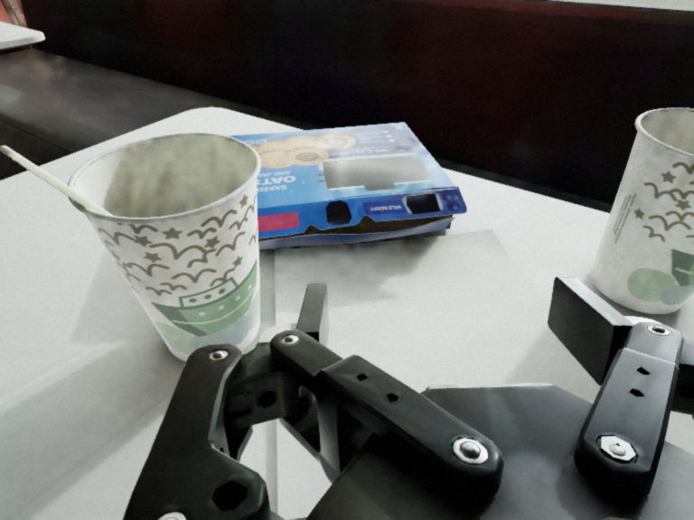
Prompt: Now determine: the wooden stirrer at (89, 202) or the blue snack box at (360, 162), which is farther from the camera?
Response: Comparing the wooden stirrer at (89, 202) with the blue snack box at (360, 162), the object at greater depth is the blue snack box.

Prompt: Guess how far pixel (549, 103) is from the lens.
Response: In camera coordinates, pixel (549, 103) has a depth of 85.2 cm.

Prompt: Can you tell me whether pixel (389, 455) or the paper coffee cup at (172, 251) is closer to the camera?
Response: Between pixel (389, 455) and the paper coffee cup at (172, 251), the one that comes first in depth is pixel (389, 455).

